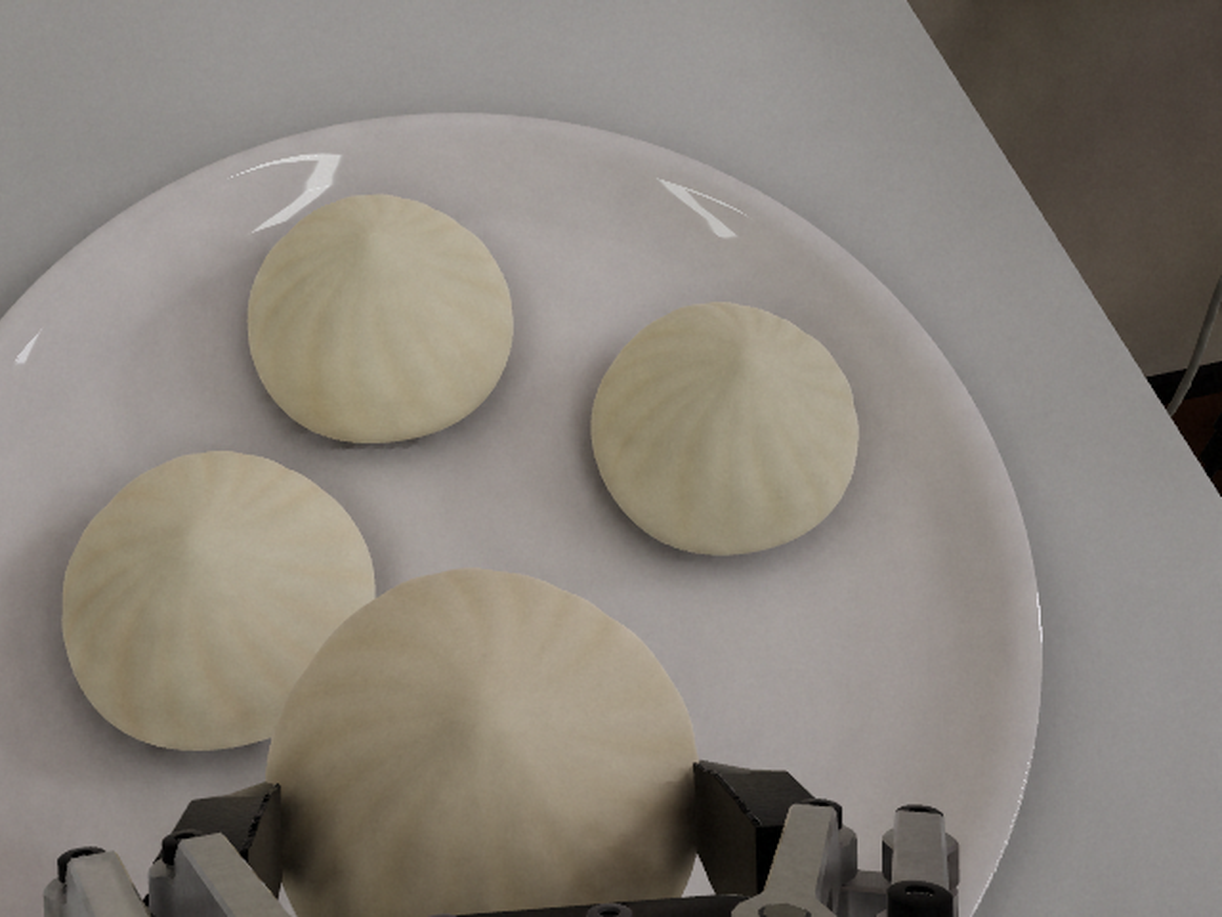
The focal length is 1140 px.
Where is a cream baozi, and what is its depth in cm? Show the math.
Location: (379, 318)
Edges: (248, 319), (513, 319)
Apparent size = 513 - 248 = 265 px
Actual size ≈ 8.0 cm
Distance = focal length * actual size / apparent size = 1140 * 8.0 / 265 = 34.4 cm
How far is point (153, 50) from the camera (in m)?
0.443
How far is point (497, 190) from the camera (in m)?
0.395
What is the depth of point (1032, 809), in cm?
31.3
